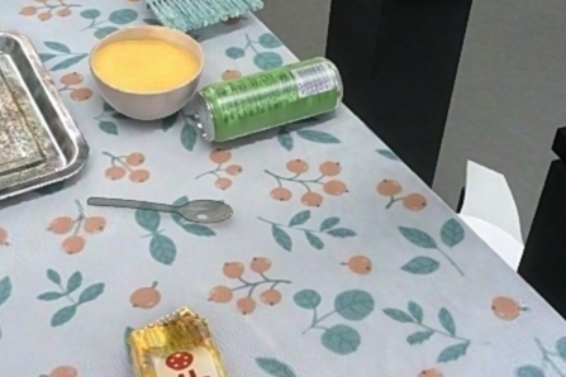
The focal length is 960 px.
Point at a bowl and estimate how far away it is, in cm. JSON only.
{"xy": [124, 76], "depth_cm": 96.9}
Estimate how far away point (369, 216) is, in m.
0.878
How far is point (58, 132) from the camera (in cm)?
94.9
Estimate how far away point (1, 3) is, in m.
1.143
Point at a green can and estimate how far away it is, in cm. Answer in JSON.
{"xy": [227, 118], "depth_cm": 92.2}
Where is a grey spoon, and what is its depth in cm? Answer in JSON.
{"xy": [213, 213], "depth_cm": 87.6}
